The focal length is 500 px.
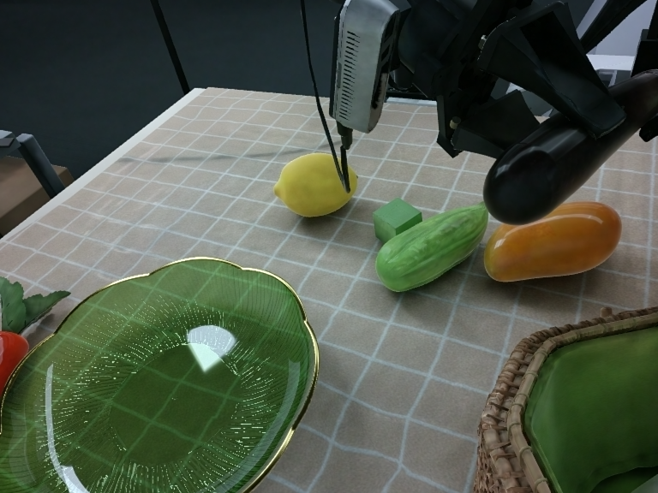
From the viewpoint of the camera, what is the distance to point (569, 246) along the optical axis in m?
0.404

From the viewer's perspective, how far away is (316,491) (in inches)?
13.27

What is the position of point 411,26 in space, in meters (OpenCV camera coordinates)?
(0.049, -0.131, 0.296)

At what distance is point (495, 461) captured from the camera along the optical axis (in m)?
0.222

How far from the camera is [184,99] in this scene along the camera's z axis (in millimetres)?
840

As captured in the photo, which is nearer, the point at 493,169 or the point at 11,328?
the point at 493,169

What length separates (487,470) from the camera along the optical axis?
0.233 meters

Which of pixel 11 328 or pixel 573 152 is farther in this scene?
pixel 11 328

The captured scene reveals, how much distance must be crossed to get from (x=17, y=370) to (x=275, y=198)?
1.006ft

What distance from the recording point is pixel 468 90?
1.045 feet

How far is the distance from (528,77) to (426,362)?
22.9 centimetres

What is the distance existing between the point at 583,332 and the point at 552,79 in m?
0.132

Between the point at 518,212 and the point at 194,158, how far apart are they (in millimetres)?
528

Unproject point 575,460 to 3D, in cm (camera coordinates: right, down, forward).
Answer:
(14.4, 12.5, 29.2)

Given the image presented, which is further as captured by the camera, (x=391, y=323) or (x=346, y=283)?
(x=346, y=283)

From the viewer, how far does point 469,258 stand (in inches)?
18.65

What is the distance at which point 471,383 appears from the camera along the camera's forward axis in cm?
37.7
